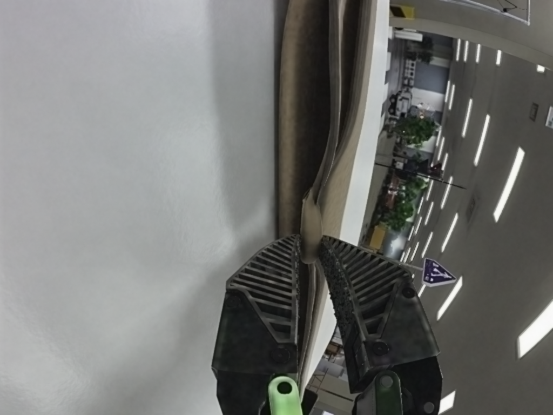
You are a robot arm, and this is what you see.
The camera sees the spot at pixel x=179, y=191 at a depth of nine centimetres.
From the camera's viewpoint, the farther of the spot at pixel x=349, y=294 and the spot at pixel x=308, y=334 is the spot at pixel x=308, y=334.
The distance between the lens and the spot at pixel x=368, y=125 is thirty-seven centimetres.
Between the spot at pixel x=228, y=226 and the spot at pixel x=99, y=239, the greater distance from the camera belongs to the spot at pixel x=228, y=226.
The estimated depth of the spot at pixel x=108, y=260 from the camera is seven centimetres.
A string stretched from the spot at pixel x=308, y=334 to the spot at pixel x=108, y=260 would measure eighteen centimetres.
Between the spot at pixel x=179, y=191 and the spot at pixel x=228, y=226, the distance is four centimetres.
